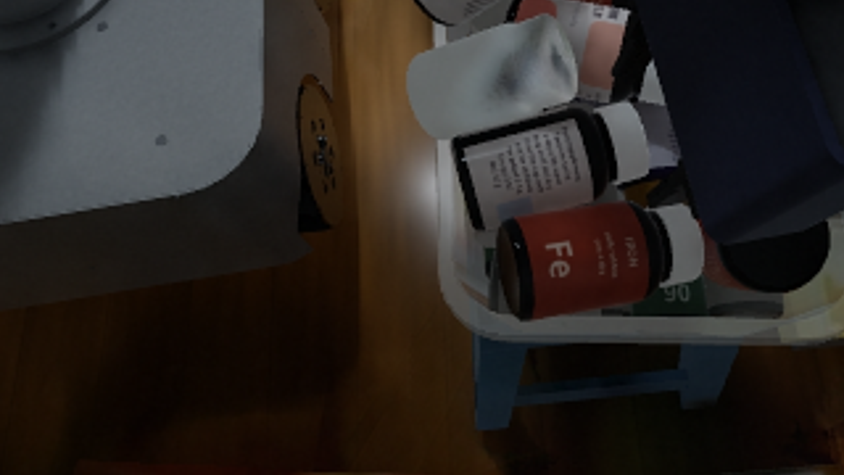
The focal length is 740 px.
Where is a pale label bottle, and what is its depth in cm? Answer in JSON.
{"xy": [539, 183], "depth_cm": 41.3}
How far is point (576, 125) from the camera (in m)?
0.417
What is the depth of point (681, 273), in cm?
41.7
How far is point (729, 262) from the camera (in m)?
0.382
